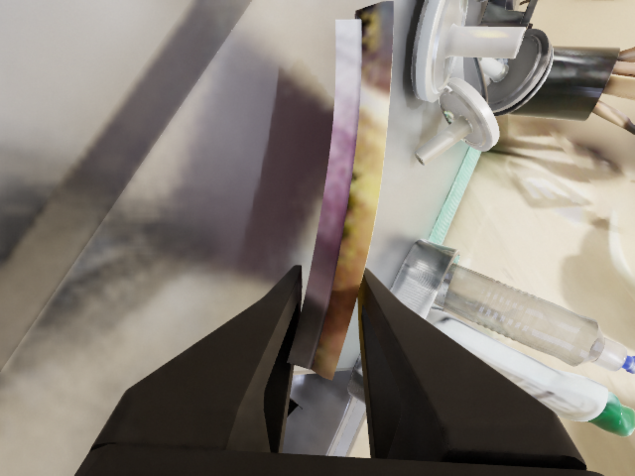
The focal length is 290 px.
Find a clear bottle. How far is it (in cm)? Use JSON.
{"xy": [580, 338], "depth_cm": 31.4}
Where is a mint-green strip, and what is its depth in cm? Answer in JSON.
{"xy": [454, 198], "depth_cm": 52.5}
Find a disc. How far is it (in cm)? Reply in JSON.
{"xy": [458, 101], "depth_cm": 25.2}
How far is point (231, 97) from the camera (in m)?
0.10
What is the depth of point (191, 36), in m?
0.08
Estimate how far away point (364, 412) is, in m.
0.46
